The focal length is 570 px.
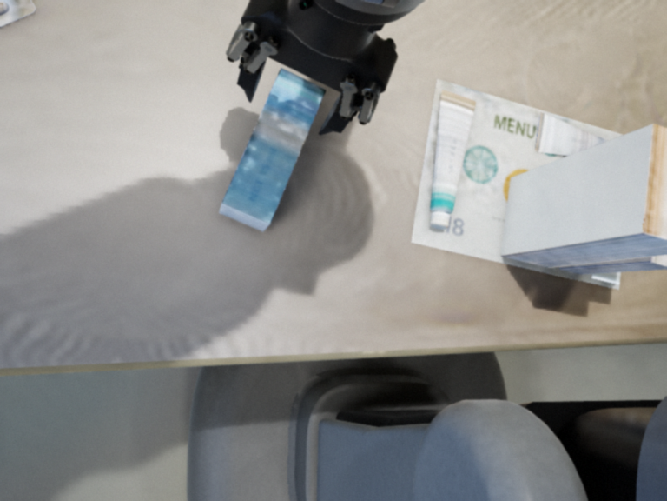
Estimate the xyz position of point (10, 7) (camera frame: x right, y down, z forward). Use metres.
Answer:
(-0.248, -0.186, 0.435)

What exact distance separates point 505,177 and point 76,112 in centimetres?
37.1

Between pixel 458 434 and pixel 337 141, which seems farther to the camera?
pixel 337 141

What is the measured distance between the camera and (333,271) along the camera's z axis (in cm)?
47.7

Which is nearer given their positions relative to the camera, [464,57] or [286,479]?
[464,57]

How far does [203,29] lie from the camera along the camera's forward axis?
0.472 meters

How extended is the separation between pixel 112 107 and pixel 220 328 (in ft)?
0.636

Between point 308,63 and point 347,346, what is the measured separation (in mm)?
234

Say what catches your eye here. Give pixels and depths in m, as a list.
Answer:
- white tube (456,143): 0.505 m

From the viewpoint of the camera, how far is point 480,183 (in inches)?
20.40

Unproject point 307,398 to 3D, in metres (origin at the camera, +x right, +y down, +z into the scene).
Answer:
(-0.039, 0.226, 0.866)

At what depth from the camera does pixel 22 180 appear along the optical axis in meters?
0.426

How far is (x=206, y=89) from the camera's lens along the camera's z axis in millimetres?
467

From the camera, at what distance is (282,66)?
0.486m

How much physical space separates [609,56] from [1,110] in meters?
0.555

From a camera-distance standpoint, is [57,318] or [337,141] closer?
[57,318]

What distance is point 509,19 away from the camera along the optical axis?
54.7cm

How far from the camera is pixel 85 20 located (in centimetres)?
45.0
